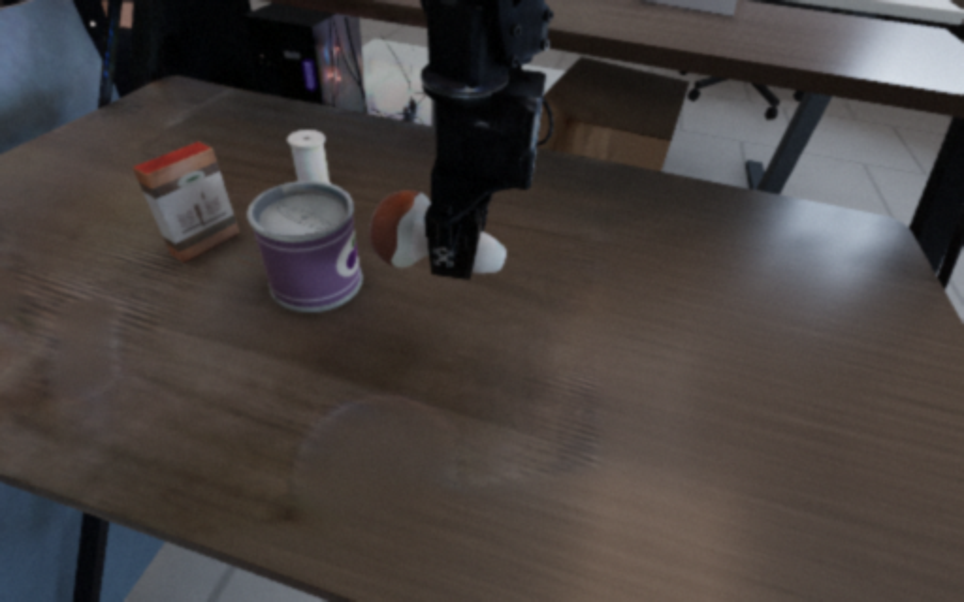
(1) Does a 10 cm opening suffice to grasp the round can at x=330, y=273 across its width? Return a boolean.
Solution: True
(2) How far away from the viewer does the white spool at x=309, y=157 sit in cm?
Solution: 41.4
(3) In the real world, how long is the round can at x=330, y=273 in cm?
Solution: 8.7
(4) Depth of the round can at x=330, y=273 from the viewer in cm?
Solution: 32.6
